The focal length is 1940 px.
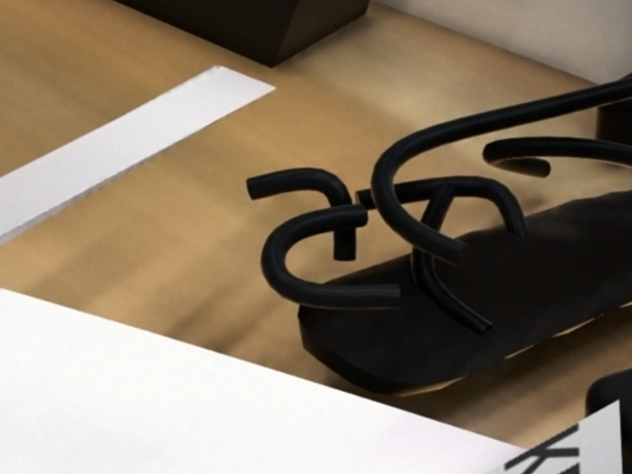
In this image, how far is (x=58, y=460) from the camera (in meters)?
0.27

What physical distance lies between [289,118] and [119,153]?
4.65 inches

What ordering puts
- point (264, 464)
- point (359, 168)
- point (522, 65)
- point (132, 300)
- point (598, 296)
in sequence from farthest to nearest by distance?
point (522, 65), point (359, 168), point (132, 300), point (598, 296), point (264, 464)

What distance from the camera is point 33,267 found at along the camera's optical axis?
401mm

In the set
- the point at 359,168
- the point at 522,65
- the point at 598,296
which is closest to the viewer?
the point at 598,296

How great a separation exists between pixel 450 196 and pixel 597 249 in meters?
0.03

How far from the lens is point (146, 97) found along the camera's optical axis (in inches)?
17.86

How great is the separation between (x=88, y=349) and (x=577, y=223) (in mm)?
113

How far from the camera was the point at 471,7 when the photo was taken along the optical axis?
0.47m

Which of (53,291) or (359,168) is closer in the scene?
(53,291)

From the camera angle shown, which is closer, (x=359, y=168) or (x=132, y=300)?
(x=132, y=300)

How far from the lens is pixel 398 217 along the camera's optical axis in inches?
13.38

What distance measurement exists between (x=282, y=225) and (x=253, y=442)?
61 mm

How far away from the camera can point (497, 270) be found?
0.35m

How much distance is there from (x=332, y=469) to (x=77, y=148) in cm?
8.3

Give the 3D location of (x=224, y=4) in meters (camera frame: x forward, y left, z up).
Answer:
(0.463, 0.022, 0.055)

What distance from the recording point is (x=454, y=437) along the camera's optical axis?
287 millimetres

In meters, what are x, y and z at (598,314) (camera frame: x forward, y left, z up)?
(0.352, -0.051, -0.014)

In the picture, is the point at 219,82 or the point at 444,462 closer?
the point at 444,462

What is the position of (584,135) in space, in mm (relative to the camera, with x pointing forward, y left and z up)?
(432, -60, 23)

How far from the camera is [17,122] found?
447mm

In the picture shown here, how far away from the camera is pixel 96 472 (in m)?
0.27

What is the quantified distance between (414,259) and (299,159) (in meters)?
0.08
